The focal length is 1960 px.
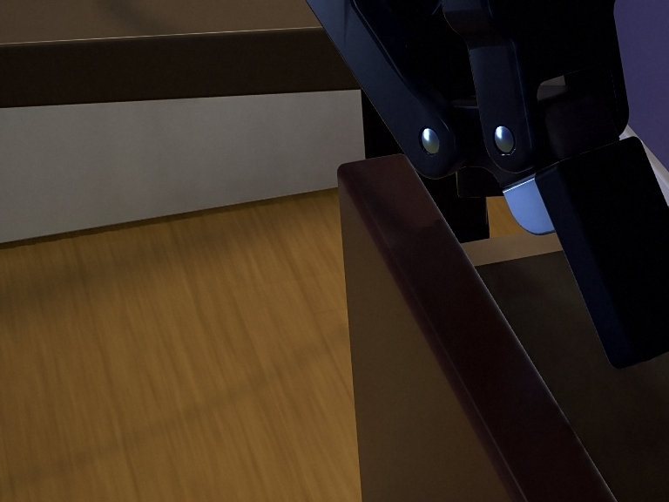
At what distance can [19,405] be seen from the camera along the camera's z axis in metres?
2.086

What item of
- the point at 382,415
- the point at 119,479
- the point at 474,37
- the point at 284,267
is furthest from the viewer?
the point at 284,267

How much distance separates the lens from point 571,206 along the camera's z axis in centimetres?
33.5

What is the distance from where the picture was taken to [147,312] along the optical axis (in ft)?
7.327

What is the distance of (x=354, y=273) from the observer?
1.340 feet

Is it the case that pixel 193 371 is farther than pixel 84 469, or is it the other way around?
pixel 193 371

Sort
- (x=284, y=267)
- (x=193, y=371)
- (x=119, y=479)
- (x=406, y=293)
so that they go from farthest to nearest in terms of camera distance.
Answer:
(x=284, y=267) > (x=193, y=371) > (x=119, y=479) > (x=406, y=293)

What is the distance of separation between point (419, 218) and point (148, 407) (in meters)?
1.703

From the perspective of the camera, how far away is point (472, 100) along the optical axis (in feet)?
1.160

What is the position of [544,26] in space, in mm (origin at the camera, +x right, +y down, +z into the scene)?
(36, -39, 337)

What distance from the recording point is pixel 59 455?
2002 mm

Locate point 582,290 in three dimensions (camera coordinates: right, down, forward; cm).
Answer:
(4.3, 0.7, 33.9)

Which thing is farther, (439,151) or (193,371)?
(193,371)

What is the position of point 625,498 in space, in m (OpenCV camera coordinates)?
(0.066, 0.056, 0.445)

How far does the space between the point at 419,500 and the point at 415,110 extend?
78 mm

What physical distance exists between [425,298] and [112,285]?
1.952 metres

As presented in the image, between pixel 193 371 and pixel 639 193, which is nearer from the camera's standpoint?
pixel 639 193

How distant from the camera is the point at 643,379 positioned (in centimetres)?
43.0

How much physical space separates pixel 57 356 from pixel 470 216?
1142 millimetres

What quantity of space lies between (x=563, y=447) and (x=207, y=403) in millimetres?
1763

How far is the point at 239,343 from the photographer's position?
2.162 metres

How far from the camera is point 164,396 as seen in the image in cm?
208.1
